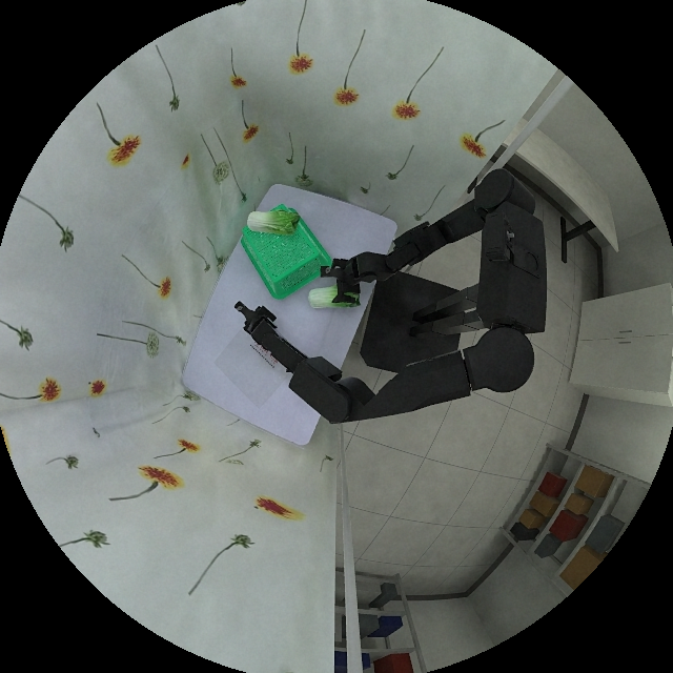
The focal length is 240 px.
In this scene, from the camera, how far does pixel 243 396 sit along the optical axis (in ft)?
2.854

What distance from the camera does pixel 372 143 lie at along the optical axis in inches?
21.84

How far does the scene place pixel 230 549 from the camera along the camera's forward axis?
279mm

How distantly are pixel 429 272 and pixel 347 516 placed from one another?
1.611 meters

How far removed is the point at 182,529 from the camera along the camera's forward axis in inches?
10.22

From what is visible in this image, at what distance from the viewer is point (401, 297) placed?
1.389 metres

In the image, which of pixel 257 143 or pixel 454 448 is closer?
pixel 257 143

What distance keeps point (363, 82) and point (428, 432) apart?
1.914 meters

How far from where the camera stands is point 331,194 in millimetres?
918

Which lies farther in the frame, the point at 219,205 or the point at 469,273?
the point at 469,273

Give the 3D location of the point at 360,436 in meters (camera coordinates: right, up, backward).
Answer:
(0.167, -0.707, -1.585)

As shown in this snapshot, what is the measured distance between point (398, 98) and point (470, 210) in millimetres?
347

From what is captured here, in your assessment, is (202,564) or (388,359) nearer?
(202,564)

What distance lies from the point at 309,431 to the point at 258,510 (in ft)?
1.453

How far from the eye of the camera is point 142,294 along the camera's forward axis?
1.626 ft

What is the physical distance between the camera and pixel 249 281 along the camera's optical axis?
894 millimetres

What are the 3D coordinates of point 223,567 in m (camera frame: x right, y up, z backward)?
(-0.187, -0.381, -0.232)
